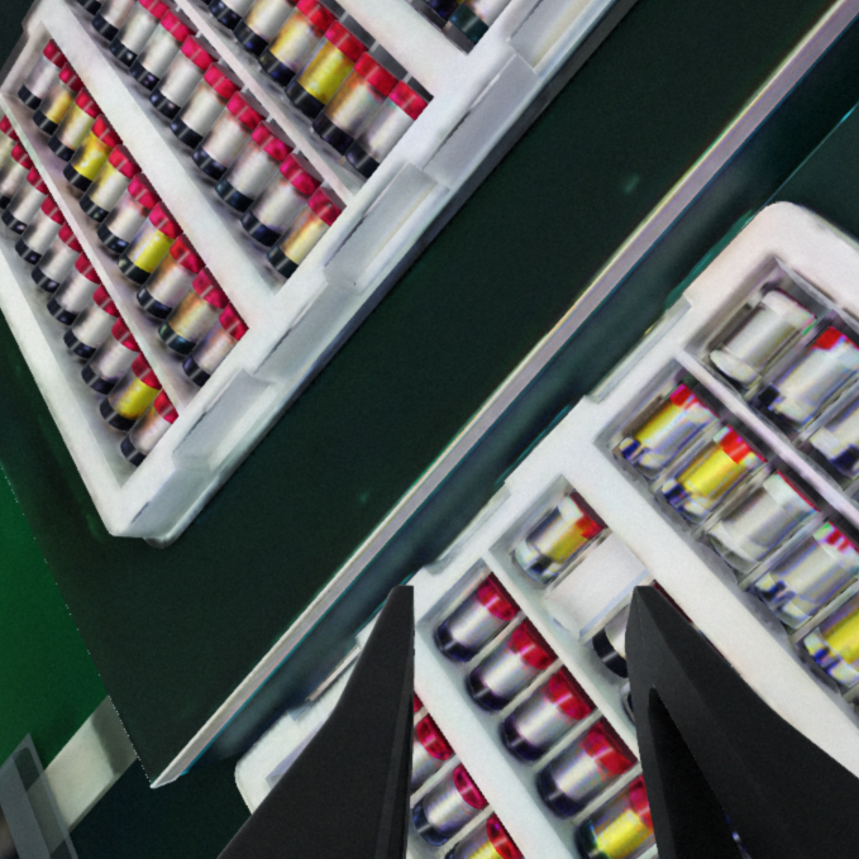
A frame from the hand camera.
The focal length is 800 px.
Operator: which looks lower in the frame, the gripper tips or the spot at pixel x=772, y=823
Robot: the spot at pixel x=772, y=823
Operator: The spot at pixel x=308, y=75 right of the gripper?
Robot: no
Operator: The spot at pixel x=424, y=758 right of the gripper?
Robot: no
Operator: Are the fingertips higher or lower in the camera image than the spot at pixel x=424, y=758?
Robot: higher
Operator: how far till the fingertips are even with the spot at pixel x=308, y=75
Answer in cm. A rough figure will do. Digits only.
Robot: 23
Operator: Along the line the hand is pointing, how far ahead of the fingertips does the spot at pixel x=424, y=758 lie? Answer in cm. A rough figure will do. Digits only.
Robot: 10
